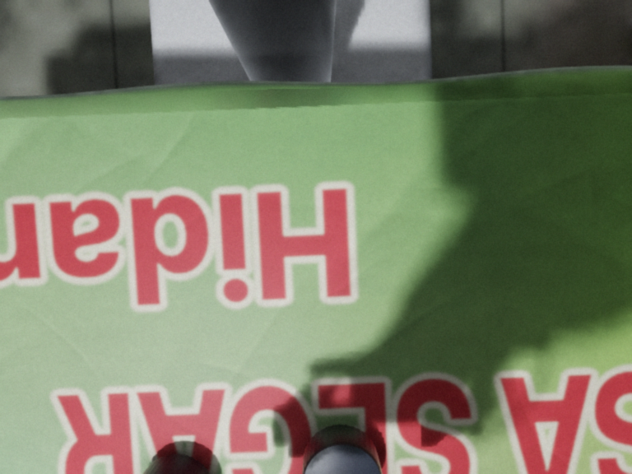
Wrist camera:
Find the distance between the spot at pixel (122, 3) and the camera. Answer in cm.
90.3 centimeters
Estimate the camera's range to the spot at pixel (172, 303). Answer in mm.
206 millimeters
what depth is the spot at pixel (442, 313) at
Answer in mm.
205 millimeters
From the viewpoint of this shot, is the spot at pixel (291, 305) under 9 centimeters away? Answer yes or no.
no
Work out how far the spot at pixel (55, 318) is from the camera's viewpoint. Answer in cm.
20.7 centimeters
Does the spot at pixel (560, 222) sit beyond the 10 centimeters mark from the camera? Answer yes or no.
yes
